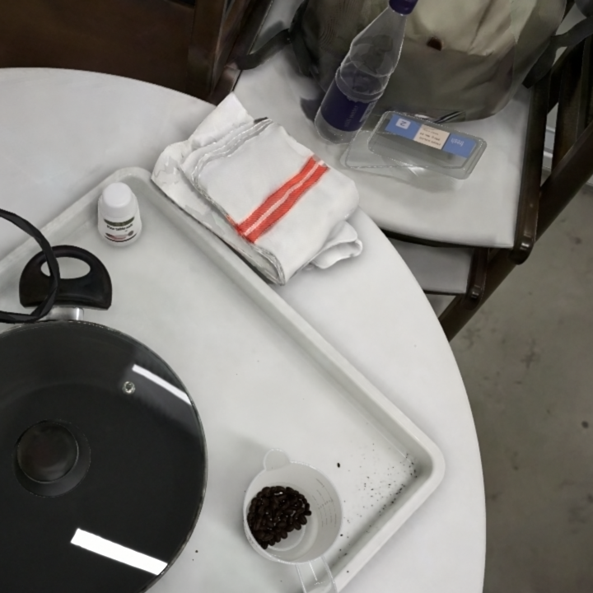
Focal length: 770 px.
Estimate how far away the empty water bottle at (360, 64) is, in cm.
97.9
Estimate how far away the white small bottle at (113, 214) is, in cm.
78.9
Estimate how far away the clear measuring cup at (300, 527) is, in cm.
66.0
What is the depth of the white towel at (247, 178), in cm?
81.1
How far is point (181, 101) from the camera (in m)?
0.89
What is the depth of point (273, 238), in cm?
77.5
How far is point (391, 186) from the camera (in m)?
1.06
